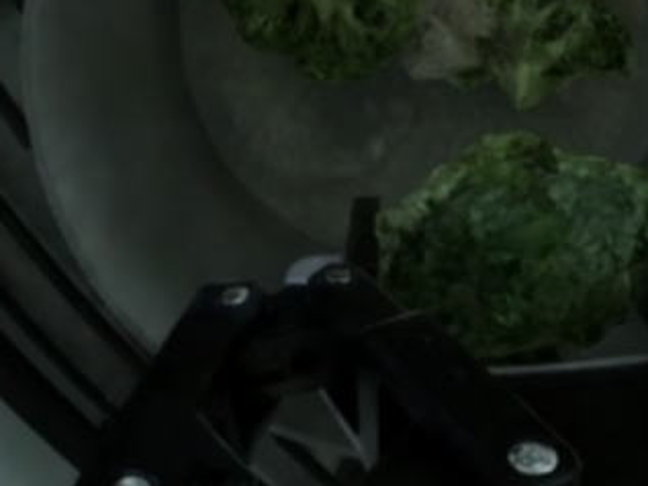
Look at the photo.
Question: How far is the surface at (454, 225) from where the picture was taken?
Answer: By my estimate, the surface at (454, 225) is 13.1 cm from the camera.

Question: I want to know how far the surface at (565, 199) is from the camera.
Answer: The picture puts the surface at (565, 199) at a depth of 12.5 cm.

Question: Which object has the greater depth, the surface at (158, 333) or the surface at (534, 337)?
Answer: Between the surface at (158, 333) and the surface at (534, 337), the object deeper in the scene is the surface at (158, 333).

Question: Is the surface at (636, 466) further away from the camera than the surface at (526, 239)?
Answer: No.

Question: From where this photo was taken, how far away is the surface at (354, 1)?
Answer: The surface at (354, 1) sits 17.7 cm from the camera.

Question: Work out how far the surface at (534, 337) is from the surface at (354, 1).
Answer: The actual distance between the surface at (534, 337) and the surface at (354, 1) is close to 10.7 cm.

